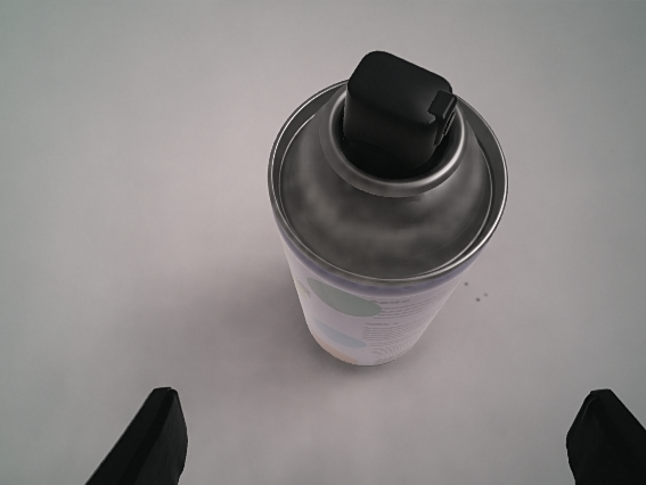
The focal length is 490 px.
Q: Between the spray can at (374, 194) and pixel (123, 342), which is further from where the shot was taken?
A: Pixel (123, 342)
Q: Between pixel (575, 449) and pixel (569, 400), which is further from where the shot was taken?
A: Pixel (569, 400)
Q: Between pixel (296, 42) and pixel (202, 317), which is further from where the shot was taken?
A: Pixel (296, 42)
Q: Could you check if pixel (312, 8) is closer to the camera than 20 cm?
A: No
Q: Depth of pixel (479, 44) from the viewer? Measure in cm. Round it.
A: 30 cm
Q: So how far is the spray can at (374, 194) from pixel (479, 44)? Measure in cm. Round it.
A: 25 cm
